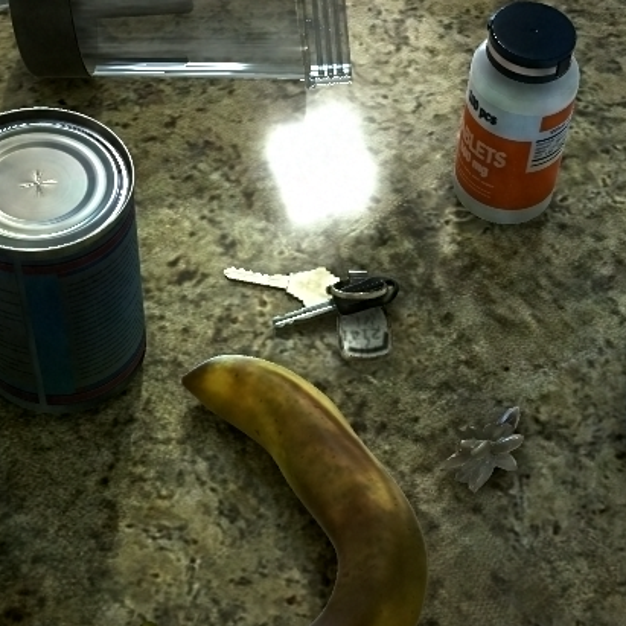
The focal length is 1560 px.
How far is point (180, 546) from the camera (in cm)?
64.7
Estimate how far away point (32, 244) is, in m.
0.590
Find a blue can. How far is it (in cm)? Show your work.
Position in the image: (67, 287)
Opposite edges: (17, 109), (94, 407)
Span in the image = sqrt((94 - 17)^2 + (407 - 109)^2) = 308 px
Real span: about 13.1 cm
Depth = focal length * real span / span in the image = 1560 * 13.1 / 308 = 66.4 cm
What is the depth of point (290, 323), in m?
0.714
